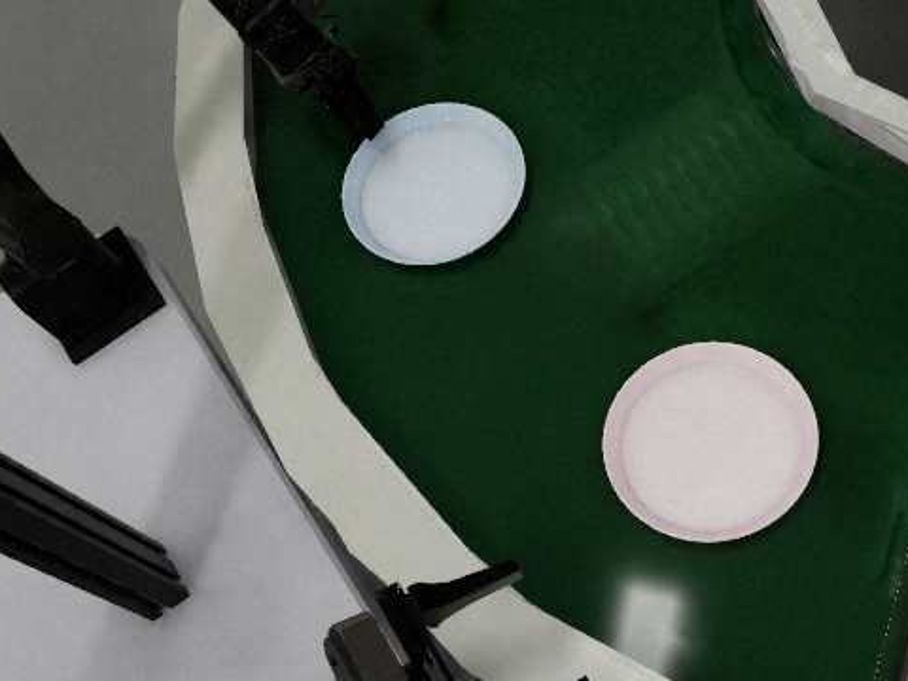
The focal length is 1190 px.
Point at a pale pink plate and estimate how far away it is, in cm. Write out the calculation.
Location: (723, 456)
Opposite edges: (603, 442), (819, 442)
Size in pixels = 819 − 603 = 216 px
Actual size ≈ 18.0 cm
Depth = focal length × actual size ÷ size in pixels = 1190 × 18.0 ÷ 216 = 99.2 cm
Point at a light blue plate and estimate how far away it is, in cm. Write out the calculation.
Location: (407, 214)
Opposite edges: (342, 184), (523, 184)
Size in pixels = 523 − 342 = 181 px
Actual size ≈ 17.8 cm
Depth = focal length × actual size ÷ size in pixels = 1190 × 17.8 ÷ 181 = 117.0 cm
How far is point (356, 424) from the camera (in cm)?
103.5
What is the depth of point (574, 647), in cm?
93.4
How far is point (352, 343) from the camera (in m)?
1.107
